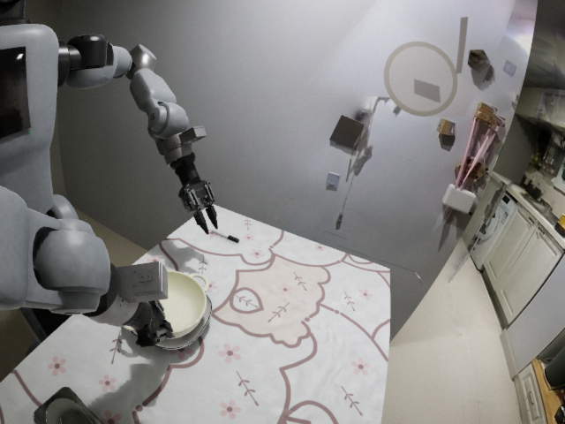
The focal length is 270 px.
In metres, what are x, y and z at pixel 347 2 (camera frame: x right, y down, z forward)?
(0.243, -0.785, 0.787)

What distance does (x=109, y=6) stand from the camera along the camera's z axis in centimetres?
105.3

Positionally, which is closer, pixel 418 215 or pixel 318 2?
pixel 318 2

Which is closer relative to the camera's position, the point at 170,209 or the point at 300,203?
the point at 300,203

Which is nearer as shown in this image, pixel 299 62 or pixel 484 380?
pixel 299 62

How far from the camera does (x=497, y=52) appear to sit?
66.8 centimetres

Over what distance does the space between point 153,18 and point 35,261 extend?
140.0cm

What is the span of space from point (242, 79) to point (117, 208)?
1301 mm

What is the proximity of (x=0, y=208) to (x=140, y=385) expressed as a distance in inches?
16.84

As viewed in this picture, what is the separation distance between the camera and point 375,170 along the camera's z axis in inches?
40.93

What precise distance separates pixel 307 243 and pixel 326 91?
580 mm

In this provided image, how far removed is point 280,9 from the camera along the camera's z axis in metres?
0.87

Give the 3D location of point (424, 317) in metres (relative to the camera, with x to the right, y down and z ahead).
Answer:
(1.026, 0.764, 1.684)

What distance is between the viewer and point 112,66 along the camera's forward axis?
1.596 feet

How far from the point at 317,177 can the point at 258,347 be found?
2.519ft

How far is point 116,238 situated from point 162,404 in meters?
1.74

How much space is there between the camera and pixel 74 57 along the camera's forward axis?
1.233 ft

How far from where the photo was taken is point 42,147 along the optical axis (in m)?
0.35

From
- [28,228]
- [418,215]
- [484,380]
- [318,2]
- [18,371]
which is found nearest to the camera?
[28,228]

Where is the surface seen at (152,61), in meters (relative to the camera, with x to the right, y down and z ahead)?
(-0.415, -0.480, 0.707)

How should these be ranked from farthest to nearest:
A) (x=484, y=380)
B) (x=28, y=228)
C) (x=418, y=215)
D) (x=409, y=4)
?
(x=484, y=380), (x=418, y=215), (x=409, y=4), (x=28, y=228)

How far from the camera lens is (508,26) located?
600mm

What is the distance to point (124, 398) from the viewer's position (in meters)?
0.36
